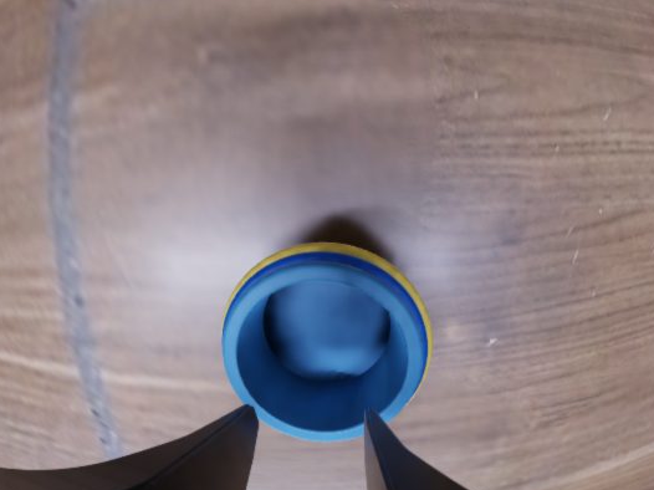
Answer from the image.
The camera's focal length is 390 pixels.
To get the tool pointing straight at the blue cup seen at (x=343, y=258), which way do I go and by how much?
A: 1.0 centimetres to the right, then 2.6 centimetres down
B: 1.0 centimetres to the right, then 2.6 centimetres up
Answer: B
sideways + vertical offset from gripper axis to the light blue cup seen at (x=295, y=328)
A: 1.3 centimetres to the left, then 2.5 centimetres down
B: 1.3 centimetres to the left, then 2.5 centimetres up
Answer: A
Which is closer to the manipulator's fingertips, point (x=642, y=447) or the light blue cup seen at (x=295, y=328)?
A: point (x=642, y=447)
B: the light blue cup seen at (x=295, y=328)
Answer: B
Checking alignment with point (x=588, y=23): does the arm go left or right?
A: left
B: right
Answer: B
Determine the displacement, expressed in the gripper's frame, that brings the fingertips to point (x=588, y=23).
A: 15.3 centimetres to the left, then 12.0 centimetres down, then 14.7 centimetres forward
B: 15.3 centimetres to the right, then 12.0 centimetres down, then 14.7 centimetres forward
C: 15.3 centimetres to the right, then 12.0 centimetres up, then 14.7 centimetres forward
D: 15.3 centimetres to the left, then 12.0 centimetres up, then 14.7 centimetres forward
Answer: C
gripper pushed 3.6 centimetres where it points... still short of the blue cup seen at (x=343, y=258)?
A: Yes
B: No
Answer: A
